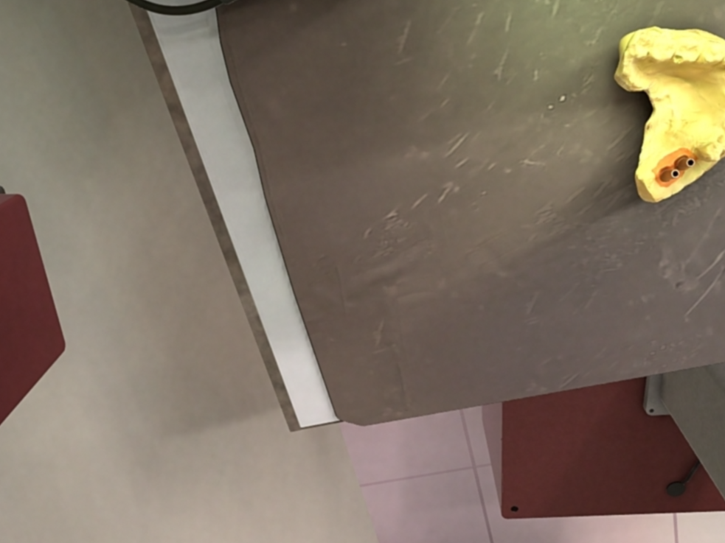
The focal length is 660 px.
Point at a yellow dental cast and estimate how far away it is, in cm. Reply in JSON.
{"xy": [691, 127], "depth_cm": 27.9}
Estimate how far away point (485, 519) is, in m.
1.47
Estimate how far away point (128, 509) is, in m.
0.54
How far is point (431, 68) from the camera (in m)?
0.29
